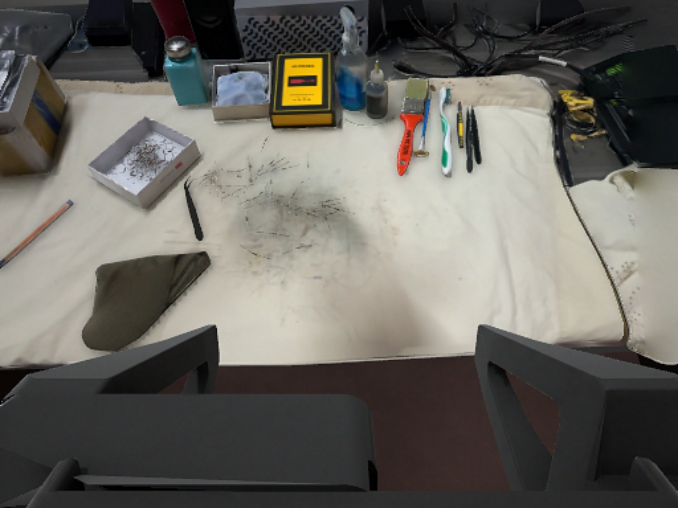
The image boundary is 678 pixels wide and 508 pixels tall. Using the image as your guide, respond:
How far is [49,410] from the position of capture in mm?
93

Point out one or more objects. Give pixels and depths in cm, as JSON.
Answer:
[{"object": "cream table cloth", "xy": [484, 257], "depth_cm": 72.3}, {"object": "small open box", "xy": [265, 70], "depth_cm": 90.8}, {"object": "blue cloth", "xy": [242, 85], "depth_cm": 87.7}, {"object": "black tweezers", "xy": [200, 234], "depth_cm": 75.3}, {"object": "black cables", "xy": [405, 68], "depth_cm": 90.9}, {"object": "teal dispenser bottle", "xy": [195, 89], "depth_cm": 86.3}]

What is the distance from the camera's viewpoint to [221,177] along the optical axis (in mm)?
811

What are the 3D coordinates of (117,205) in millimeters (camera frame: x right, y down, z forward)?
(-344, -75, 790)

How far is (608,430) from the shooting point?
0.331 ft

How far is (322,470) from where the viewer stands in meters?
0.079

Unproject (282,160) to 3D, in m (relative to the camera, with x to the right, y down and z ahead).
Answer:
(-0.091, -0.151, 0.824)

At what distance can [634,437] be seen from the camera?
0.101 meters

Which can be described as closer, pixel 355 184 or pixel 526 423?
pixel 526 423

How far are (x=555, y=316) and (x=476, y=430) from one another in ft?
2.472

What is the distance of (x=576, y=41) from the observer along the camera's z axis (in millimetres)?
950

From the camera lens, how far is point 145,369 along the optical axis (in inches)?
4.57

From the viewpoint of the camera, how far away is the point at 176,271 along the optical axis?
0.710 metres

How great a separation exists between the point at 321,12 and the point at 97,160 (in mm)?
444

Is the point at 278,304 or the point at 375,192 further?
the point at 375,192

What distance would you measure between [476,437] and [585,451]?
1.313 metres

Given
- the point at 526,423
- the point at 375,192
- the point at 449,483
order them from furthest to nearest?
the point at 449,483 → the point at 375,192 → the point at 526,423

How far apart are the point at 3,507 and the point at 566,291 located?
0.692 metres
